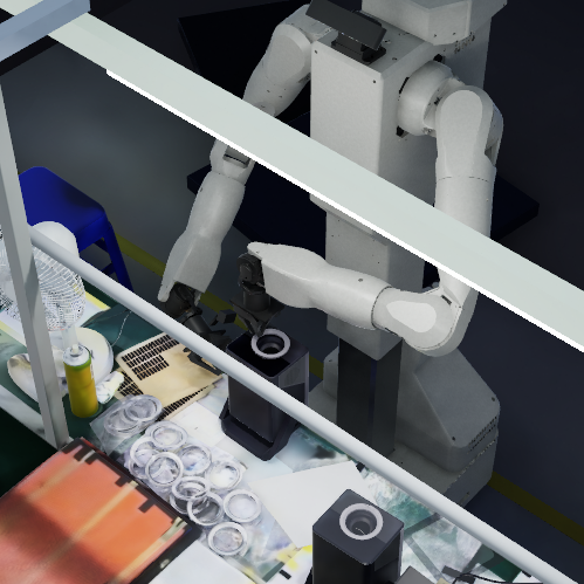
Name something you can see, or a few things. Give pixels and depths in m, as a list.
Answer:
- orange-red rectangular slab [11, 575]: 2.958 m

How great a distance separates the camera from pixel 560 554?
3.860m

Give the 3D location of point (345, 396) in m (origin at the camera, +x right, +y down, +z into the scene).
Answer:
(0.139, 0.268, 3.596)

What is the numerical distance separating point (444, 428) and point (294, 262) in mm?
994

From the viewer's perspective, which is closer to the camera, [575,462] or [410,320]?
[410,320]

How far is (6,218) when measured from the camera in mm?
2735

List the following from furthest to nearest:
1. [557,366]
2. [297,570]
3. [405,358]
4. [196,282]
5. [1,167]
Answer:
[557,366] → [405,358] → [196,282] → [297,570] → [1,167]

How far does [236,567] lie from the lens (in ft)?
9.869

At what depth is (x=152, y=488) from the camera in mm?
3148

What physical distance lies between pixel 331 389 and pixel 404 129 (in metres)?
1.216

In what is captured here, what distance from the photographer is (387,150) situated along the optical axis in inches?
113.30

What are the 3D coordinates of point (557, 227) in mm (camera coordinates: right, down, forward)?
(916, -222, 4800)

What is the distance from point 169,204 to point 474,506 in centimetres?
160.2

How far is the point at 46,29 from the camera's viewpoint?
2.538 metres

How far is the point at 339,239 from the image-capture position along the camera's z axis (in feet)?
10.519

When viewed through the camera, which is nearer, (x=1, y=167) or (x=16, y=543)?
(x=1, y=167)

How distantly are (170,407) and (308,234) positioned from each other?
58.54 inches

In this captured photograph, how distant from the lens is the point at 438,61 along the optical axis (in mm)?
2873
